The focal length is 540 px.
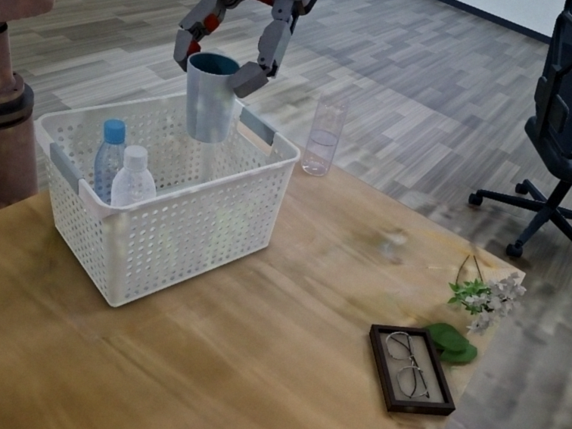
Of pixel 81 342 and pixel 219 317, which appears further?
pixel 219 317

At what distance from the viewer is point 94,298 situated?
0.833m

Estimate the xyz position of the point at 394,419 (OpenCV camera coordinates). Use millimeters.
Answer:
(158, 298, 781)

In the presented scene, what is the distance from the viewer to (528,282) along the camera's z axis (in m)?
2.326

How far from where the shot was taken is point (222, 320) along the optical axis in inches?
33.62

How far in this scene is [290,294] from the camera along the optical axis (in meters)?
0.930

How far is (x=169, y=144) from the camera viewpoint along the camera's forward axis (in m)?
1.010

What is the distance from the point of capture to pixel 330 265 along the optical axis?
1011mm

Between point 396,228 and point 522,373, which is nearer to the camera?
point 396,228

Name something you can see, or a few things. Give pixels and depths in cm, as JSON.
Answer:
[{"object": "tumbler", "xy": [209, 69], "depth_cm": 82.3}, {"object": "dark brown shallow tray", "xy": [433, 365], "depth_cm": 85.6}, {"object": "thin rimmed eyeglasses", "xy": [416, 387], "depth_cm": 80.2}, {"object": "clear plastic cup", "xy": [330, 120], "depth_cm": 114.8}, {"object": "white plastic basket", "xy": [184, 231], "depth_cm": 81.5}]

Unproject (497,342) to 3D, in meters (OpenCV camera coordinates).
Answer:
(0.788, 0.476, 2.003)

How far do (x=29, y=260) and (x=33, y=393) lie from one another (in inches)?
9.69

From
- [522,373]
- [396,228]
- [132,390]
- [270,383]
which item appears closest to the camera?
[132,390]

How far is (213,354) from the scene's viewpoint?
80.0 centimetres

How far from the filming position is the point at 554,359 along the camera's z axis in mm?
2000

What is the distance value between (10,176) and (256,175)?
49.8cm

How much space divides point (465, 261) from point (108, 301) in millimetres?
702

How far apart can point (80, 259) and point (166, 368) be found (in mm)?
243
